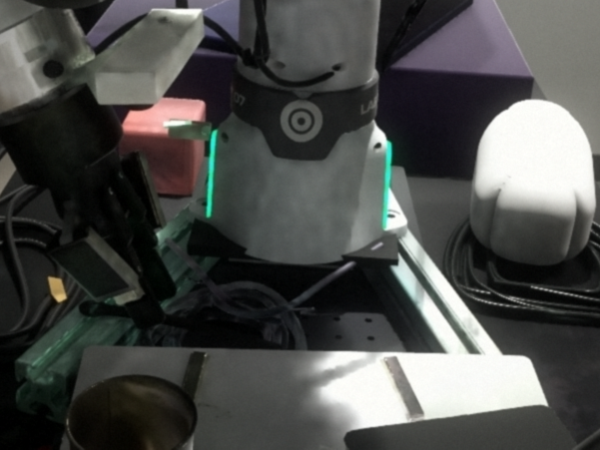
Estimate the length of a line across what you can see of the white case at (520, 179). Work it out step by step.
Physical size ≈ 10.8 cm
Endpoints: (474, 172), (594, 192)
Size in the image = √((594 − 474)² + (192 − 172)²) = 122 px
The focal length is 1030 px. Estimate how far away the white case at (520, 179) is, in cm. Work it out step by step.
Distance from the camera = focal length × physical size ÷ size in the image = 1030 × 10.8 ÷ 122 = 91.2 cm
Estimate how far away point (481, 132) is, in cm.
108.8
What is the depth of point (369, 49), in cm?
79.3
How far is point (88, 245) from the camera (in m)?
0.641
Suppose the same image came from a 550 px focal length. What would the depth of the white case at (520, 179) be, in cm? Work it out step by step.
Distance from the camera = focal length × physical size ÷ size in the image = 550 × 10.8 ÷ 122 = 48.7 cm
